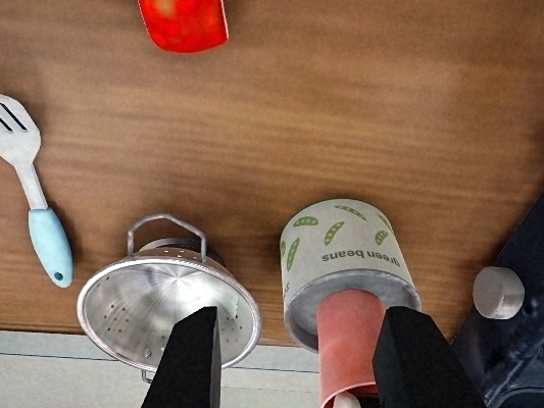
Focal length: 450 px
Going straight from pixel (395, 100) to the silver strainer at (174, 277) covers 0.158 meters.
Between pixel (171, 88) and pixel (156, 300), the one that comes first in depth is pixel (171, 88).
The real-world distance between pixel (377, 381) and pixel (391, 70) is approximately 0.134 meters.
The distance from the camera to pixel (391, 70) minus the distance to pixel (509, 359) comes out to -0.062 meters.
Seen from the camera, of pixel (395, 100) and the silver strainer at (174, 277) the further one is the silver strainer at (174, 277).
